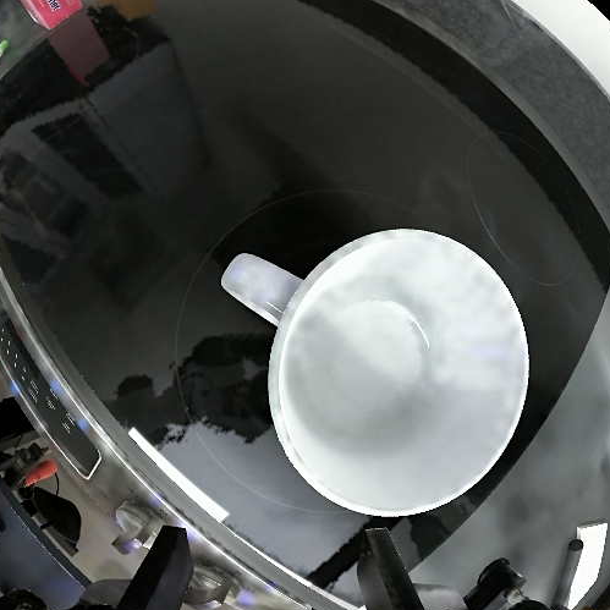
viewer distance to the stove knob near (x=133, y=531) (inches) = 6.5
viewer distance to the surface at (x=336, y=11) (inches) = 9.9
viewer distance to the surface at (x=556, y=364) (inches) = 8.6
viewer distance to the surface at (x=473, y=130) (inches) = 9.5
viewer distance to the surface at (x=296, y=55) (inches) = 9.2
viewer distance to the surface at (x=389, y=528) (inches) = 7.4
